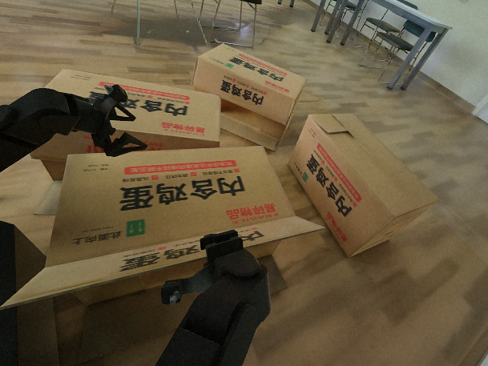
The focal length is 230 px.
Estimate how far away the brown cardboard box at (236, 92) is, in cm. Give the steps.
True size ≈ 62.1 cm
Endpoints: (193, 74), (292, 116)
Size in pixels = √((292 - 193)² + (116 - 74)²) = 108 px
Depth = focal length · true size / size in pixels = 230 · 62.1 / 108 = 132.2 cm
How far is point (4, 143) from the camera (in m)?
0.435
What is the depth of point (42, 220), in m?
0.813
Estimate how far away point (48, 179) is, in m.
0.915
